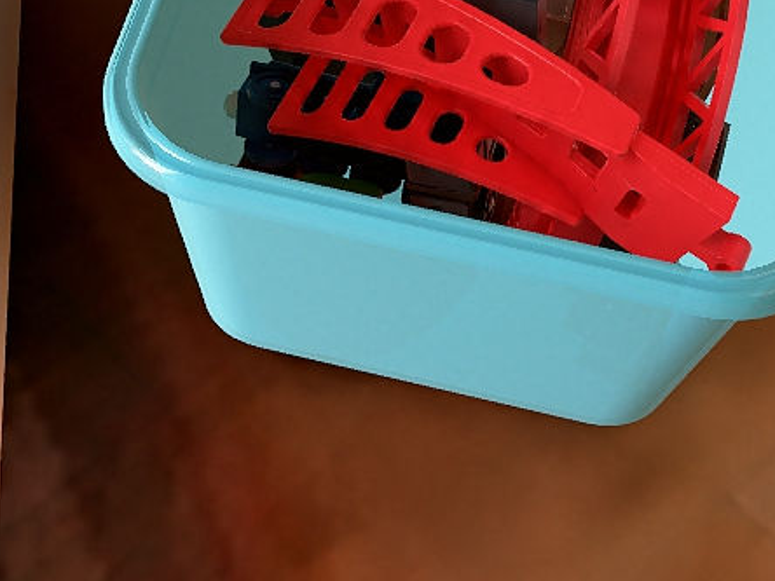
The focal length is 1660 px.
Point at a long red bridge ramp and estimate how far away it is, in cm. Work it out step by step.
Position in the image: (522, 102)
Edge pixels: (232, 16), (708, 175)
Apparent size = √((708 - 232)² + (175 - 16)²) = 502 px
True size ≈ 15.8 cm
Depth = focal length × true size / apparent size = 1660 × 15.8 / 502 = 52.2 cm
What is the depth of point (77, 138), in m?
0.655
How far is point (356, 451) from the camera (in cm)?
58.6
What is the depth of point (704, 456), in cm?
58.9
